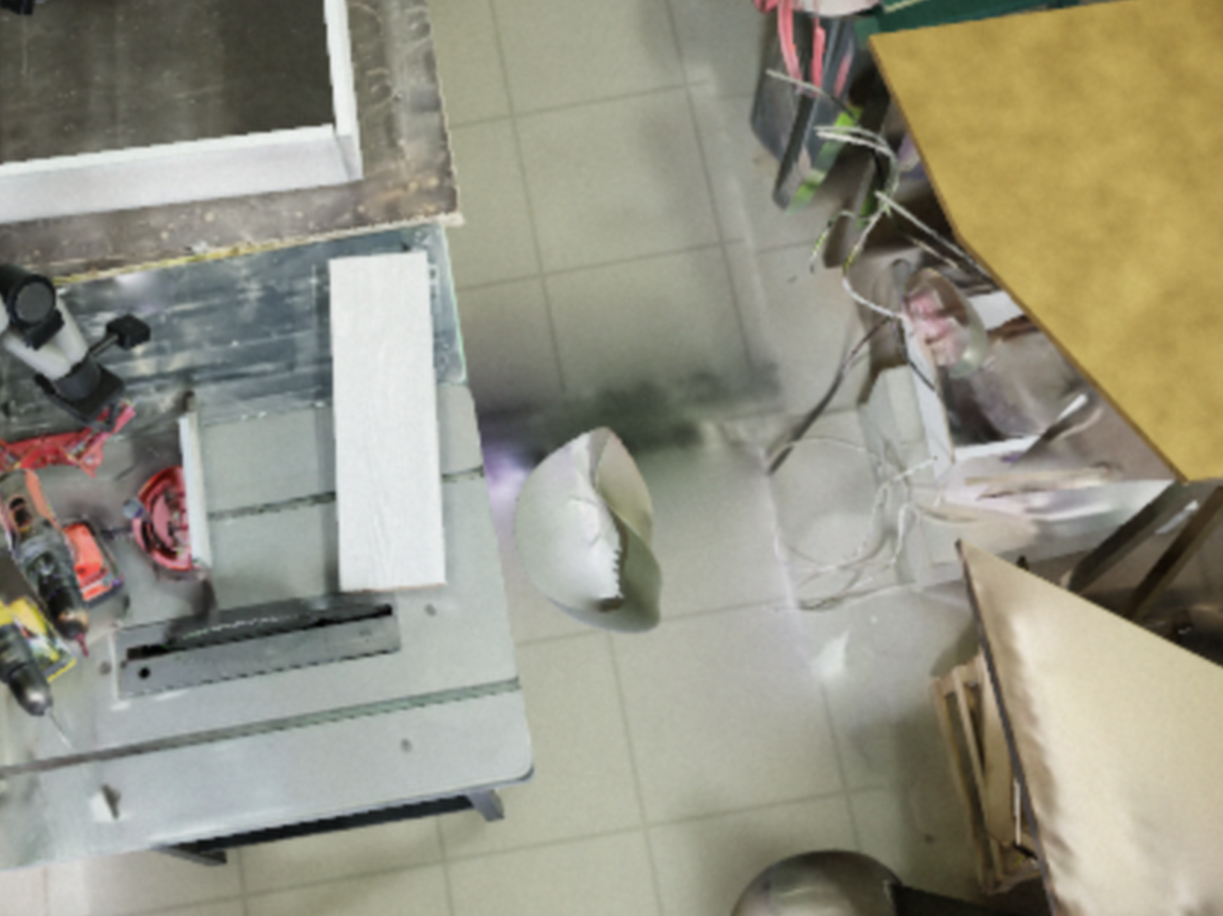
- Does a 0.3 meters opening suffice to grasp the white board @ <396, 540> across its width? Answer yes or no.
- yes
- Longest visible extent of the white board @ <396, 540>? Roughly is fine.
- 0.5 meters
- Quick one: depth of the white board @ <396, 540>? Roughly is fine.
- 2.1 meters
